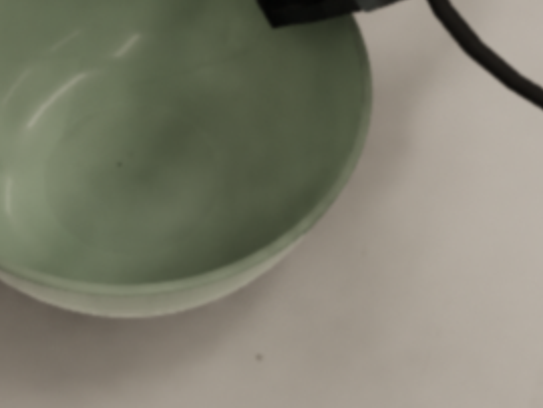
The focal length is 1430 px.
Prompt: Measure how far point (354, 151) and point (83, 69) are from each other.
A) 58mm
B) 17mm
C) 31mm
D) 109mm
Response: D) 109mm

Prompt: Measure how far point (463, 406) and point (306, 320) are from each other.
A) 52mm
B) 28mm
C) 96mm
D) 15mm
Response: A) 52mm

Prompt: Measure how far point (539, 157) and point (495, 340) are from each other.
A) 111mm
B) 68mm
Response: B) 68mm

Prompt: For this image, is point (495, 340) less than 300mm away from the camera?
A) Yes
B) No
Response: B) No

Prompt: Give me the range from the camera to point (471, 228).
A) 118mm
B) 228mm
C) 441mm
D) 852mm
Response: C) 441mm

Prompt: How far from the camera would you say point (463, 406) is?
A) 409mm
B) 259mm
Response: A) 409mm

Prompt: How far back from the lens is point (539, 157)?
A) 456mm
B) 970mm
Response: A) 456mm

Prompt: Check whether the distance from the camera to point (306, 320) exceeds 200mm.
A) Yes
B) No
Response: A) Yes

